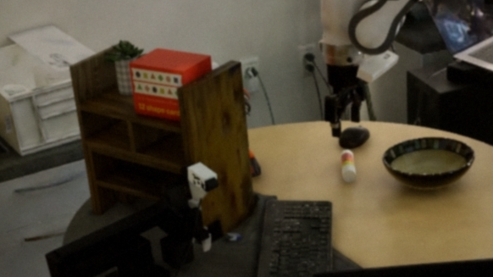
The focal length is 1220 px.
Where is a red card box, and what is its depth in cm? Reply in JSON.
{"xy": [157, 88], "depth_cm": 241.5}
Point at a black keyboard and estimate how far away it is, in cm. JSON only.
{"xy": [280, 263], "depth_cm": 236.3}
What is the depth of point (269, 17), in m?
4.09
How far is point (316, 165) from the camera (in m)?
2.81
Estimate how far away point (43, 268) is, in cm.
350.6
